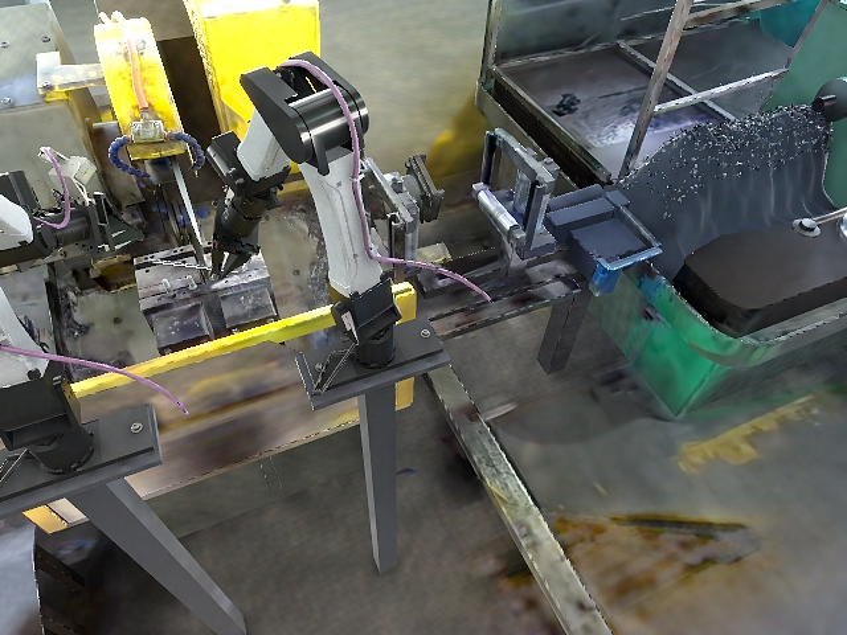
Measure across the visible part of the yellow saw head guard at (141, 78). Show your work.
Actual size ~ 10.2 cm
Endpoints: (108, 89), (164, 71)
Size in pixels = sqrt((164 - 108)**2 + (89 - 71)**2) = 59 px
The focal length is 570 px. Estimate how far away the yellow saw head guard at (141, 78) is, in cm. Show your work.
Distance = focal length * actual size / size in pixels = 570 * 10.2 / 59 = 98.5 cm
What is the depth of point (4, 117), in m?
1.059
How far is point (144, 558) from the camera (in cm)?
101.0
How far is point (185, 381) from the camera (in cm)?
93.8
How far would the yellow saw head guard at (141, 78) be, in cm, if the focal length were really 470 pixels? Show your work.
Distance = focal length * actual size / size in pixels = 470 * 10.2 / 59 = 81.3 cm
